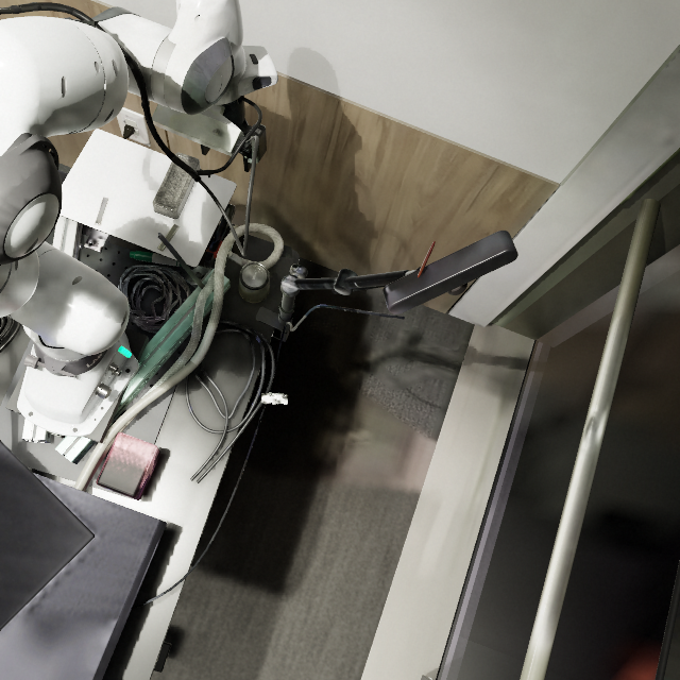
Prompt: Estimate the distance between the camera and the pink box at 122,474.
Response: around 4.0 ft

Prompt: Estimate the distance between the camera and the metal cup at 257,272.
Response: around 4.5 ft

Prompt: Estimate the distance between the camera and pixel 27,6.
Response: around 2.7 ft

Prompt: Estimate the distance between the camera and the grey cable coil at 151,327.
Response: around 4.4 ft

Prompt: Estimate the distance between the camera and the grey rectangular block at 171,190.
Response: around 4.5 ft

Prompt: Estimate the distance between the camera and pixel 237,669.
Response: around 6.6 ft

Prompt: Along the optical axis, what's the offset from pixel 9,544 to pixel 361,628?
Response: around 3.2 ft

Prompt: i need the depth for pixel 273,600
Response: around 6.8 ft

